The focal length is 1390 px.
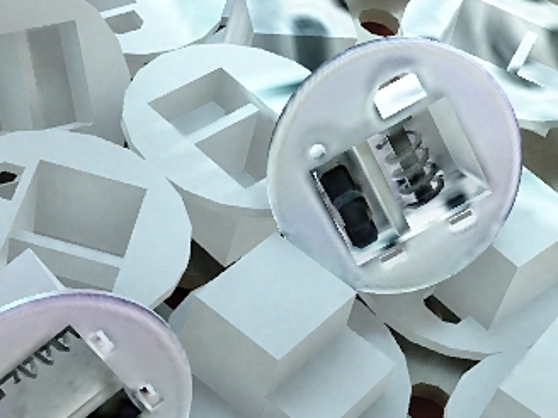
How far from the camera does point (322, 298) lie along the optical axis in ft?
0.566

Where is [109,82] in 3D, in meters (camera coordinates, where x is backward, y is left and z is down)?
(-0.193, 0.024, -0.018)

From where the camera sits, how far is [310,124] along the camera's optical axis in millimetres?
175

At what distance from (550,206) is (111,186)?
0.199 feet

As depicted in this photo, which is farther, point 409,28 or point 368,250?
point 409,28

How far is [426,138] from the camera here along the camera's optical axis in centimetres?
19.2

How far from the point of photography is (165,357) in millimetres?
151

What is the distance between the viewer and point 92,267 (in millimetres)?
172

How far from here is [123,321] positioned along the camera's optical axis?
0.146m

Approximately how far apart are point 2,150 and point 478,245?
6.3 cm

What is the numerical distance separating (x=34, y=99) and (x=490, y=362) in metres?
0.072

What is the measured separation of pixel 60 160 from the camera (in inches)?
7.08

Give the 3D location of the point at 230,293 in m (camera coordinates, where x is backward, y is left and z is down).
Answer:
(-0.170, 0.006, 0.010)

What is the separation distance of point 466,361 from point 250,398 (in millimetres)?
37

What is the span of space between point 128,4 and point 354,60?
0.051m

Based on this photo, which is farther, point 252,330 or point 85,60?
point 85,60

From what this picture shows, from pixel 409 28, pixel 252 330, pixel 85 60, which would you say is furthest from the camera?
pixel 409 28

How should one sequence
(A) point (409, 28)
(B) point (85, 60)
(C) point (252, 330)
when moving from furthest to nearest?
(A) point (409, 28) > (B) point (85, 60) > (C) point (252, 330)

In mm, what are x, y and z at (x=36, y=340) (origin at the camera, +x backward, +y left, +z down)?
(-142, 25, 14)

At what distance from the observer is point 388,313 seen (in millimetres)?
191

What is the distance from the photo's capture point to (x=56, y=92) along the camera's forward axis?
0.644 ft

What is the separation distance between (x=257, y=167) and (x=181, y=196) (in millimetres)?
23
